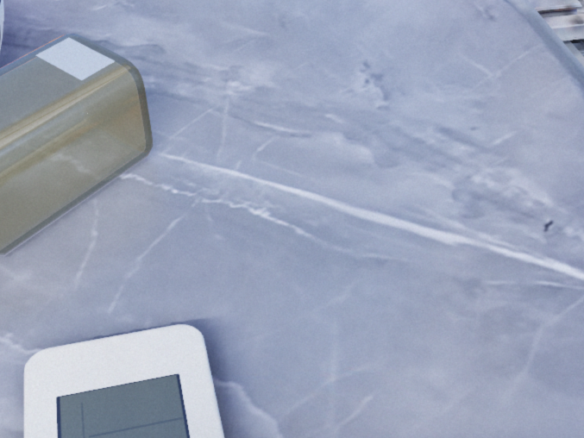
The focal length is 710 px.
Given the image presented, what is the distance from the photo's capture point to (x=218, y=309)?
239mm

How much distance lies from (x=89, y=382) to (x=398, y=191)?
14.4cm

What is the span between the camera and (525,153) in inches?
11.90

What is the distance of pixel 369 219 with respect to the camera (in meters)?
0.271

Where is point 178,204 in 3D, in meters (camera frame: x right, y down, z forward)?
(-0.044, -0.005, 0.274)

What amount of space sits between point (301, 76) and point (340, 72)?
19 mm

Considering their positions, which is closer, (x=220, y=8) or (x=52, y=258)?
(x=52, y=258)

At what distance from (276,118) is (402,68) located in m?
0.073

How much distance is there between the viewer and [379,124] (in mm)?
314

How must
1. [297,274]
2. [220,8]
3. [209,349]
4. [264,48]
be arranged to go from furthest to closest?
[220,8] > [264,48] > [297,274] > [209,349]

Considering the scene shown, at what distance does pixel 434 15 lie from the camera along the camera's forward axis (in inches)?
15.12

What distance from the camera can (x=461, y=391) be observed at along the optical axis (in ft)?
0.718

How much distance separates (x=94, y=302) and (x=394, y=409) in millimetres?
106

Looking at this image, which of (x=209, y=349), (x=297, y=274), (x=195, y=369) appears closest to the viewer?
(x=195, y=369)

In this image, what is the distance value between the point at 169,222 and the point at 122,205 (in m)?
0.021

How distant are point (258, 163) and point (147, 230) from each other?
0.057 meters

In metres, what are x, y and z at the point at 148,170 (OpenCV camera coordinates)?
(-0.058, -0.020, 0.288)

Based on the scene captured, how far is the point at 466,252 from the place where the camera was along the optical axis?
0.261 metres

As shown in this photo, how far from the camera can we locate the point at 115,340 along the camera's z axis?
20.6 cm

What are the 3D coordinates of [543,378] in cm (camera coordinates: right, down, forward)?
(7.9, 5.0, 22.4)

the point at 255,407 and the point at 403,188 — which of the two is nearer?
the point at 255,407

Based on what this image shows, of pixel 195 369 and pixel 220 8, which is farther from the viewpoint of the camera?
pixel 220 8

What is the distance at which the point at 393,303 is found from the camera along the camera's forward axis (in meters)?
0.243
